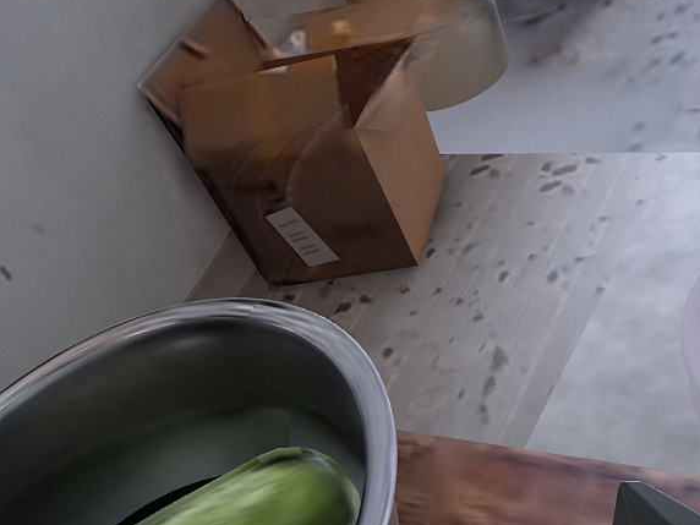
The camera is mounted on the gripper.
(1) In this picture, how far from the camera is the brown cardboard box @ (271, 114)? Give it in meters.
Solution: 1.704
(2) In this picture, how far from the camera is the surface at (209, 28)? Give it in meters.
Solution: 1.867
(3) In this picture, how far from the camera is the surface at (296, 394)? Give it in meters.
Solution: 0.503
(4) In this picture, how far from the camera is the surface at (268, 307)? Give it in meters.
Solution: 0.483
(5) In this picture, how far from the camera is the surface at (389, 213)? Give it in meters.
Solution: 1.780
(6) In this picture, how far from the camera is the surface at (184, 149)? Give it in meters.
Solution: 1.786
